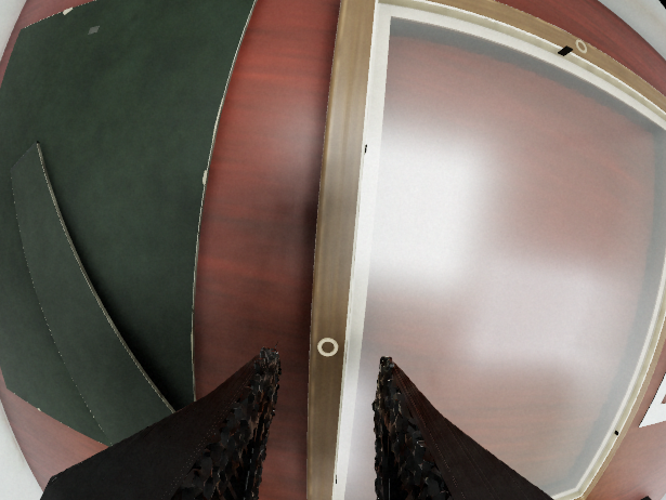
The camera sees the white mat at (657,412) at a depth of 5.9 inches.
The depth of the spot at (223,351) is 5.4 inches.
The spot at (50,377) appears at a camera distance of 5.4 inches.
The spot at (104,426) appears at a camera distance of 5.1 inches.
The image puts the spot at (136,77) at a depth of 4.6 inches.
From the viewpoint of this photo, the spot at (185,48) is 4.5 inches away.
